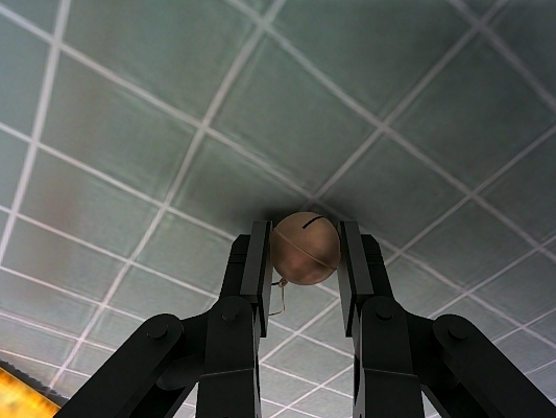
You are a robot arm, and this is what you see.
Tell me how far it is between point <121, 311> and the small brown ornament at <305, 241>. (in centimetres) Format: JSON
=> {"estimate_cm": 11.7}
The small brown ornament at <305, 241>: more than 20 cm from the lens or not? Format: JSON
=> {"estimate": false}
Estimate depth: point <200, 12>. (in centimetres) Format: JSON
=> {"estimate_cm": 9.8}
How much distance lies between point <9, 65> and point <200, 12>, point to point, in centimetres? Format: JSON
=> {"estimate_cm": 6.1}
